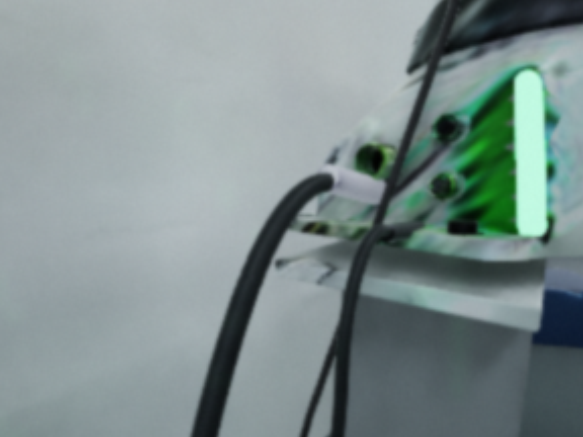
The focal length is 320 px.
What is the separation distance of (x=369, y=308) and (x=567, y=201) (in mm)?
123

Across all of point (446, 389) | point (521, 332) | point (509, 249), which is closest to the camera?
point (509, 249)

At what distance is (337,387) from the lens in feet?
0.417

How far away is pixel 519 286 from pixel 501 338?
0.116 ft

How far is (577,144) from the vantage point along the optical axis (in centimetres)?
15.0

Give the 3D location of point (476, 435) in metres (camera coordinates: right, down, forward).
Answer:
(0.113, 0.131, 0.183)

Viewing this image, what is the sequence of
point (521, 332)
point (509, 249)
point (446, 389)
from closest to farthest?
point (509, 249) < point (521, 332) < point (446, 389)

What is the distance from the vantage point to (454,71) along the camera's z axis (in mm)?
183

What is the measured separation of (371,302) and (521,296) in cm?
9.2

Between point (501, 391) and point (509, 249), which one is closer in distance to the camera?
point (509, 249)

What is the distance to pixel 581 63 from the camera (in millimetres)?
152

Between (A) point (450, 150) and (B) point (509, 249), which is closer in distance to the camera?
(B) point (509, 249)

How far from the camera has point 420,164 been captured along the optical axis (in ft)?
0.630

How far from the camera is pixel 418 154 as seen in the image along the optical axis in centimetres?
19.3

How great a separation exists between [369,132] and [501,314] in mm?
131

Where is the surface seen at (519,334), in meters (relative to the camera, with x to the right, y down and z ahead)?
(0.123, 0.063, 0.168)

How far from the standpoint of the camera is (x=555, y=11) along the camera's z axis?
0.508 ft

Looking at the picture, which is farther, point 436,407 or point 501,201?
point 436,407

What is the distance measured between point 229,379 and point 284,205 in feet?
0.236

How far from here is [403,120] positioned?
7.79 inches

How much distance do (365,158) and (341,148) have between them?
0.097 ft

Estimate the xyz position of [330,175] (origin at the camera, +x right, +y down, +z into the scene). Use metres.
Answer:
(0.022, -0.021, 0.164)

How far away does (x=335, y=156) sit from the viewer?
0.238 meters
